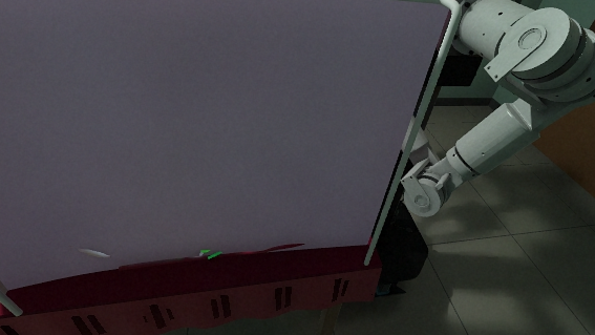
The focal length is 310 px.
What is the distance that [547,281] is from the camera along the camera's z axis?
1.58 m

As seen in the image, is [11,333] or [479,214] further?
[479,214]

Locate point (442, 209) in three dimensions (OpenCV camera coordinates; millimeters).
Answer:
(930, 267, 1927)

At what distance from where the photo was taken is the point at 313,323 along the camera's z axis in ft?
4.56

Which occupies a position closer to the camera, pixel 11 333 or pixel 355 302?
pixel 11 333

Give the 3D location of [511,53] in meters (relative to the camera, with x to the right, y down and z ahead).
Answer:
(0.349, -0.186, 0.470)

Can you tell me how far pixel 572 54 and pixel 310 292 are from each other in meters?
0.72

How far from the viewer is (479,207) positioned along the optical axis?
1957mm

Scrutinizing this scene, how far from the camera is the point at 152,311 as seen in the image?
74.1cm

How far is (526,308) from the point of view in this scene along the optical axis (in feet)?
4.84

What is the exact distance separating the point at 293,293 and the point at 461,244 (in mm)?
1344

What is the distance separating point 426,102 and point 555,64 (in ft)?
0.64

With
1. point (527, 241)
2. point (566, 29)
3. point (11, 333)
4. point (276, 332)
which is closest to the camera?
point (566, 29)

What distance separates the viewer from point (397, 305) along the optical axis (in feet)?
4.80

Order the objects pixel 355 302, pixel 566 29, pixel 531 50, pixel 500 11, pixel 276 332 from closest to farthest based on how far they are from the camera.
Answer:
pixel 566 29, pixel 531 50, pixel 500 11, pixel 276 332, pixel 355 302

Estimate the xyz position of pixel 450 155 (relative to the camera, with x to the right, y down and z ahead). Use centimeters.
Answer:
(34.6, -2.6, 67.1)

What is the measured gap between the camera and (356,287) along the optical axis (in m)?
0.83

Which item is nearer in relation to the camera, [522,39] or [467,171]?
[522,39]

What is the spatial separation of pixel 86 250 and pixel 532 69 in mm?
897

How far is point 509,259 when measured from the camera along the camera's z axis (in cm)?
167.3

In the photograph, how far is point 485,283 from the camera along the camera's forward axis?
156.5cm

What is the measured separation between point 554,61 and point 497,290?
59.34 inches

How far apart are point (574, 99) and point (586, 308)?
1625 millimetres
